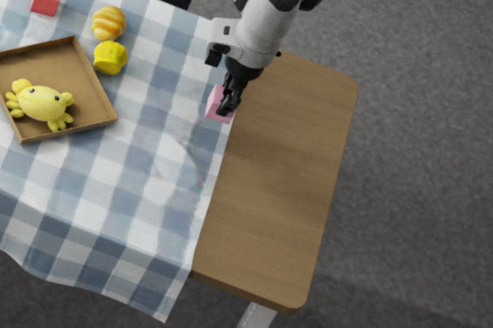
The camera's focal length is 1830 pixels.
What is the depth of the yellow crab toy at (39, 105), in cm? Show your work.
Real size ≈ 12.4 cm
Edges: (5, 95), (68, 114)
Size in the image = sqrt((68 - 5)^2 + (114 - 95)^2) = 66 px
Distance = focal length * real size / size in the image = 1830 * 12.4 / 66 = 343.8 cm
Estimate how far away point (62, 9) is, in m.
3.652
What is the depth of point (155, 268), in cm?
333.8
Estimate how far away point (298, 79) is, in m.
3.690
